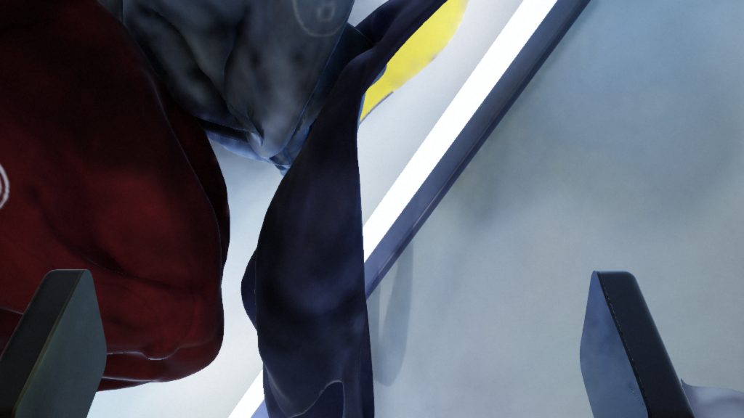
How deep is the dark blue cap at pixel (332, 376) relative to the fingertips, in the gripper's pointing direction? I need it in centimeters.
Roughly 14.5 centimeters ahead of the tips.

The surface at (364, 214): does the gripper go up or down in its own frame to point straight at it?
In the tool frame, the vertical direction toward the surface at (364, 214) is down.

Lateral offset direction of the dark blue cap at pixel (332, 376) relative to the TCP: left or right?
Left.

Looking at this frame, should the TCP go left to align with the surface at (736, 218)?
No

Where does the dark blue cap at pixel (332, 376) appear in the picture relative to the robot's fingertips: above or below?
In the picture, the dark blue cap at pixel (332, 376) is below the robot's fingertips.

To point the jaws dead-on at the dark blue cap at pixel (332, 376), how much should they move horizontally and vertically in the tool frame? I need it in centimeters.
You'd move 1.2 centimeters left and 15.9 centimeters down.

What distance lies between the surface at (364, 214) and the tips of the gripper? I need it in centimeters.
38.5 centimeters from the fingertips.

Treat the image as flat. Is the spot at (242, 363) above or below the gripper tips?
The spot at (242, 363) appears below the gripper tips in the image.

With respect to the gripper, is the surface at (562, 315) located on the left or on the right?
Right!

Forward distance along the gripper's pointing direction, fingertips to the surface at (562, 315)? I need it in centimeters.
Something like 21.5 centimeters.

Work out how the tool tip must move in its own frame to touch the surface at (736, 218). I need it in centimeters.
The hand-frame displacement from the fingertips to the surface at (736, 218) is 17.7 centimeters right, 11.3 centimeters down and 20.3 centimeters forward.

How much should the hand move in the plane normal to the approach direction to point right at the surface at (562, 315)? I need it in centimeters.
It's 10.5 centimeters right and 18.0 centimeters down in the gripper's frame.

